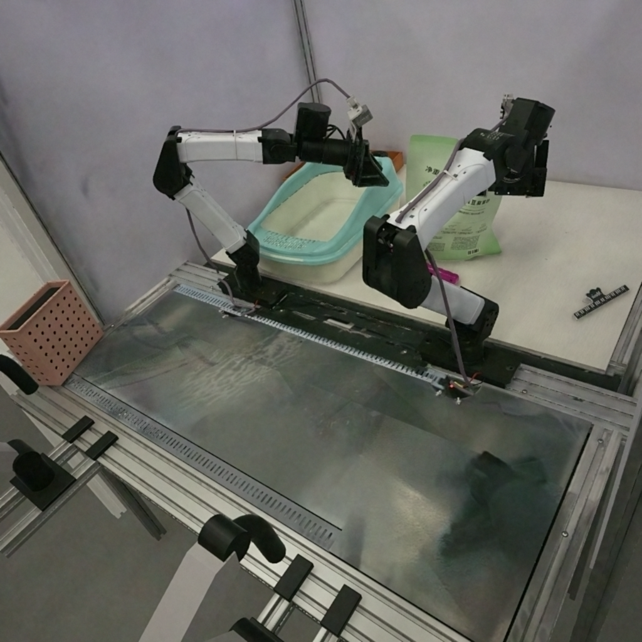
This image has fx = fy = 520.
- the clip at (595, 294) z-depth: 114.4 cm
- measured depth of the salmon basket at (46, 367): 123.2 cm
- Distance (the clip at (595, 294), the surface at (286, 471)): 76.2 cm
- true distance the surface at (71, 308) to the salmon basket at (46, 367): 16.0 cm
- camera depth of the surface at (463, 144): 81.5 cm
